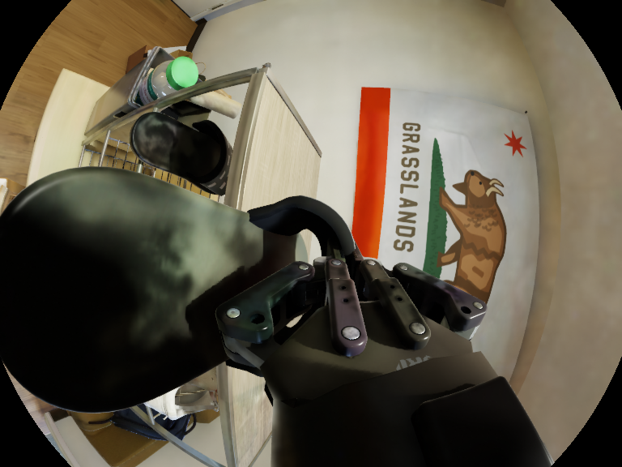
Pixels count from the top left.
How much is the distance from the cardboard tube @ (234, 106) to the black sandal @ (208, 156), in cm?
approx. 16.8 cm
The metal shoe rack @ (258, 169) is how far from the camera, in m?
approx. 0.246 m
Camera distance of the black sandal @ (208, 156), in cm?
approx. 41.6 cm
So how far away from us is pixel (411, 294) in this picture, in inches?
approx. 4.9 in
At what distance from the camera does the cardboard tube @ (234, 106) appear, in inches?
approx. 18.9 in
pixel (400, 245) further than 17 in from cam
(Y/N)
Y
